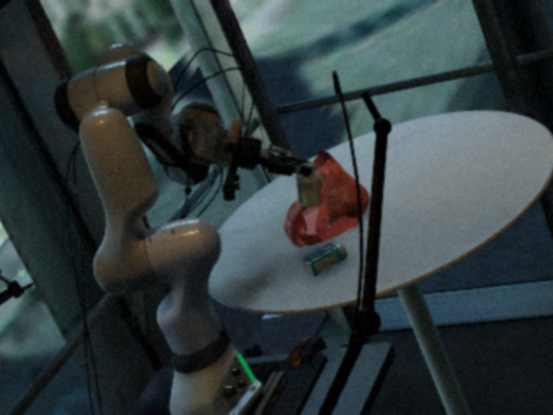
<question>How far into the scene is the pill bottle near (307, 190), counting from the camera (feet)?</question>
<answer>9.5ft</answer>
<question>The spot at (500, 389) closer than 26ft to the lens? (Y/N)</question>
<answer>Y</answer>
<question>Camera distance of the blue container near (326, 252) (feet)?</question>
<answer>9.4ft</answer>
<question>How far does the spot at (231, 366) sit from the spot at (330, 280) (feet)?</question>
<answer>1.3ft</answer>
<question>depth from camera for the spot at (231, 366)
Measure in feet.</question>
<answer>8.2ft</answer>
<question>What is the true 3D distance from the pill bottle near (307, 190) to the blue container near (326, 252) (feet)?</question>
<answer>0.5ft</answer>
